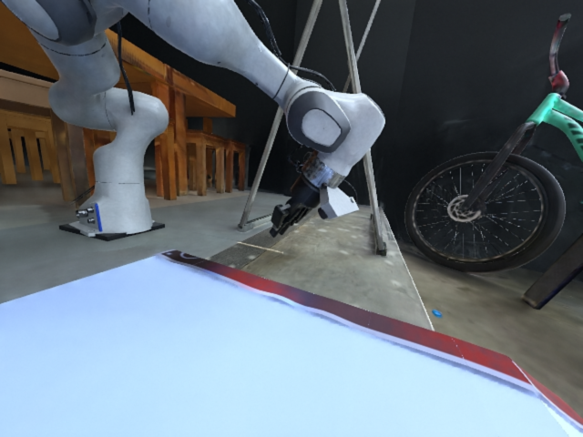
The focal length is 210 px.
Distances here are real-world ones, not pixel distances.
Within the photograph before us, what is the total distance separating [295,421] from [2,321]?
0.372m

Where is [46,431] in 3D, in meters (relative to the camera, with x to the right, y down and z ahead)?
(-0.187, 0.162, 0.164)

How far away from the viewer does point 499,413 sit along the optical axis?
20.3 centimetres

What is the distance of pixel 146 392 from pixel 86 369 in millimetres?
74

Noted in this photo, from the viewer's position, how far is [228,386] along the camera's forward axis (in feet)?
0.682

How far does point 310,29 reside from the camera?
0.568 m

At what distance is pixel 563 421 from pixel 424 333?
125mm

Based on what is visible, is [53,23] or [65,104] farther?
[65,104]

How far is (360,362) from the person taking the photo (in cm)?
24.6

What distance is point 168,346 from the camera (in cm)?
24.8

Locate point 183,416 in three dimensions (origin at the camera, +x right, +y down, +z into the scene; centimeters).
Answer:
(-9.1, 16.6, 18.0)

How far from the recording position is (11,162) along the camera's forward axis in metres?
1.389

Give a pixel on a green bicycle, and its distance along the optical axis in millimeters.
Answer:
(412,229), 1416 millimeters

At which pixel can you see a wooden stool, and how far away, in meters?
(199, 174), 1.512 meters

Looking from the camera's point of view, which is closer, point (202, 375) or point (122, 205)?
point (202, 375)

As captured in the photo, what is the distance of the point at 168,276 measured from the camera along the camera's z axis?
0.403 m

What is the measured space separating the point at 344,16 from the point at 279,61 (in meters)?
0.252

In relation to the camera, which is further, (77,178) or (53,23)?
(77,178)

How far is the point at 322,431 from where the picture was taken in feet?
0.581
